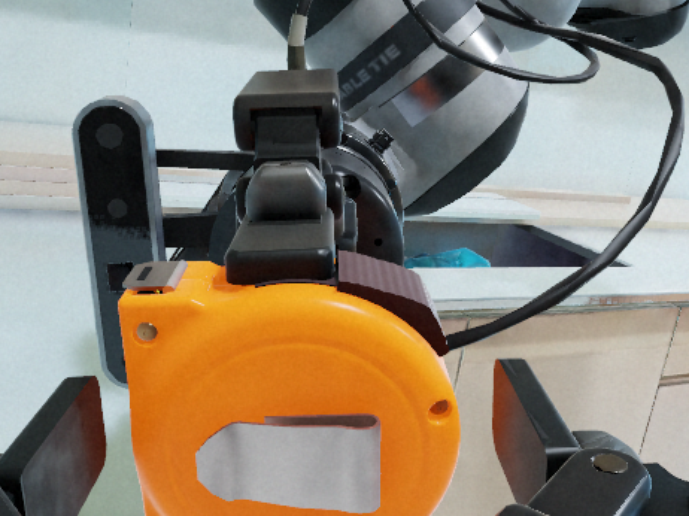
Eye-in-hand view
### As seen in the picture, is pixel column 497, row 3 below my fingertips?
no

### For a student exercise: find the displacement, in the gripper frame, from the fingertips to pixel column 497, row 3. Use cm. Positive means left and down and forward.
(-13.5, -11.0, 40.3)

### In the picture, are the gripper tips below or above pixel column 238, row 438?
above

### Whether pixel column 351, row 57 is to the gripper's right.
yes

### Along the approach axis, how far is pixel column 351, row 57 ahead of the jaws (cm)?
21.9

